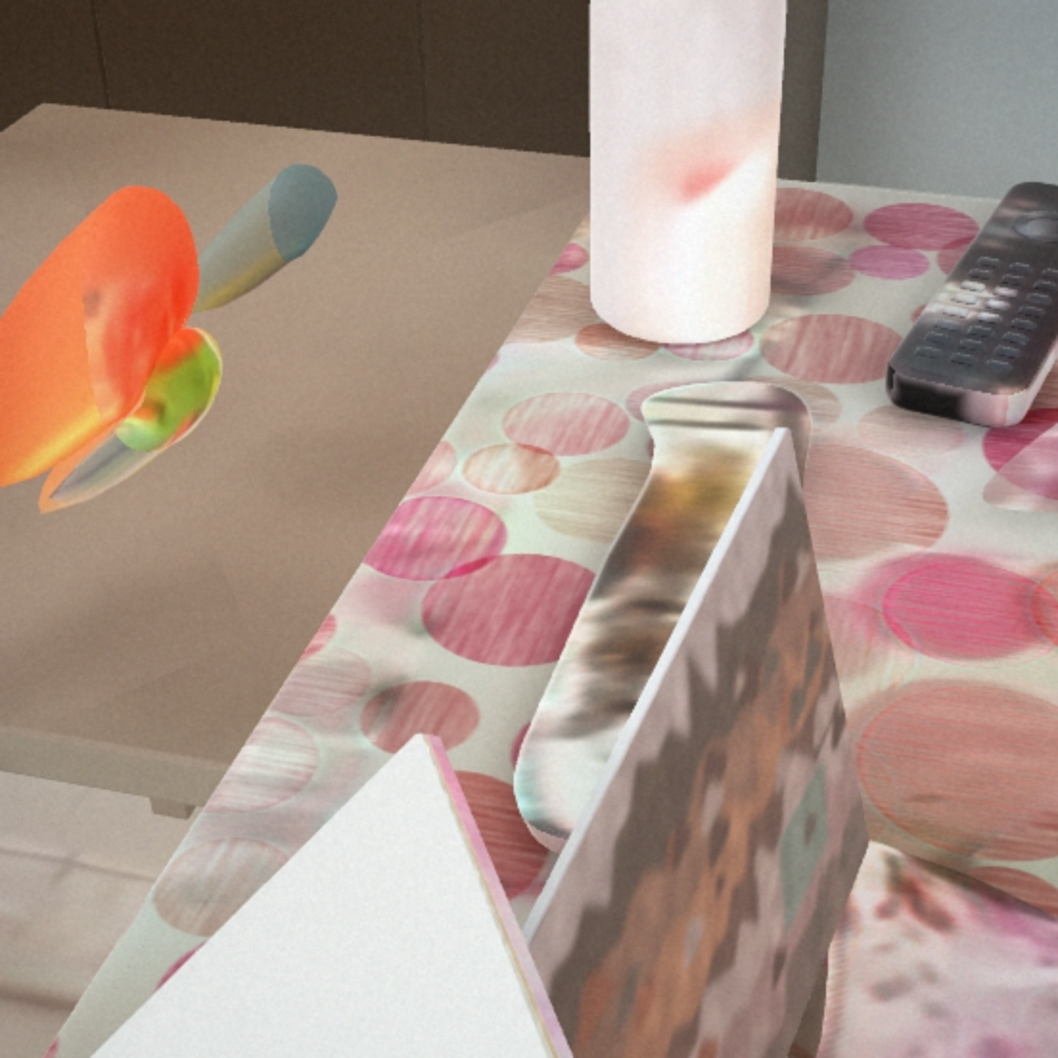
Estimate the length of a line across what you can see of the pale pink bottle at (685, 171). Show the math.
True size ~ 7.0 cm
Endpoints: (590, 171), (776, 171)
Size in pixels = 776 - 590 = 186 px
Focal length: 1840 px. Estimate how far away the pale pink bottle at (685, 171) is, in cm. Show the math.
Distance from the camera = focal length * true size / size in pixels = 1840 * 7.0 / 186 = 69.2 cm
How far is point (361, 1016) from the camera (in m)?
0.28
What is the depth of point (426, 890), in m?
0.28
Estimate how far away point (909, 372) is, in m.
0.66
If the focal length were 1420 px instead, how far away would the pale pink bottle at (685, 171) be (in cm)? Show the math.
Distance from the camera = focal length * true size / size in pixels = 1420 * 7.0 / 186 = 53.4 cm
